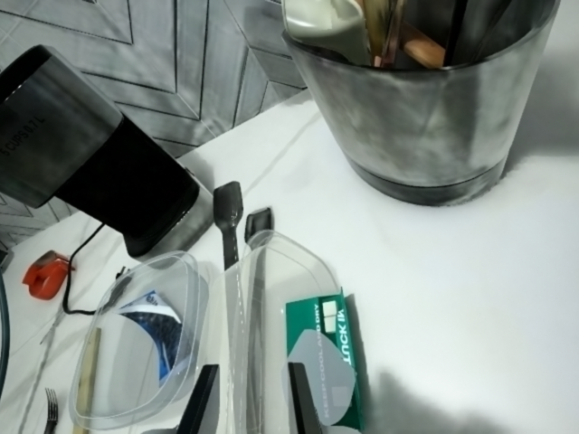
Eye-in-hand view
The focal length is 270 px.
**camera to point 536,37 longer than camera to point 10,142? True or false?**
false

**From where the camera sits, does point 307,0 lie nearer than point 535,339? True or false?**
false

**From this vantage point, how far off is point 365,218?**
282 mm

